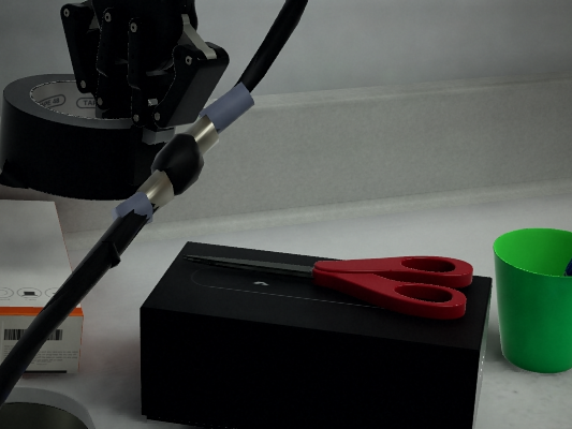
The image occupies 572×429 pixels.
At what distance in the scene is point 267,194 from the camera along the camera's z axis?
1.089 metres

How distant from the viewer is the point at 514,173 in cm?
116.6

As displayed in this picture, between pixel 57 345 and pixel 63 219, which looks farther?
pixel 63 219

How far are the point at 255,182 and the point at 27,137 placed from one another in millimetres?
282

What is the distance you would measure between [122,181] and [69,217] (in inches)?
7.91

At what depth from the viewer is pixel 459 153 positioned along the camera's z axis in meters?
1.139

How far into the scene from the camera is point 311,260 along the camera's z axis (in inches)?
33.23

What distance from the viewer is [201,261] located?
2.706ft

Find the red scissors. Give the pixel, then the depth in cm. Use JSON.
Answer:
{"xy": [379, 283], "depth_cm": 79.3}

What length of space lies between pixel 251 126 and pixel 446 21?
0.194m

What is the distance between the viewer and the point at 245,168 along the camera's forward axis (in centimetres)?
107.3

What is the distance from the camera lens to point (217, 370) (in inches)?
30.74

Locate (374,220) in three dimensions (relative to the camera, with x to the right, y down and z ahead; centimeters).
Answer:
(7.4, 0.5, 110.9)

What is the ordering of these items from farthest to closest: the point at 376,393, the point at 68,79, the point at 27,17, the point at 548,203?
the point at 548,203
the point at 27,17
the point at 68,79
the point at 376,393

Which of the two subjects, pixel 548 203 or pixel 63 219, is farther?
pixel 548 203

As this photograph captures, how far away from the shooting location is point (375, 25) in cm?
108.9

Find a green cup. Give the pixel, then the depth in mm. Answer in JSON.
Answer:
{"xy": [536, 296], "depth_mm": 845}

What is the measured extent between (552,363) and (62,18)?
39.2 cm

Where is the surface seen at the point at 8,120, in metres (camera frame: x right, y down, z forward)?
(-0.179, -0.061, 0.850)
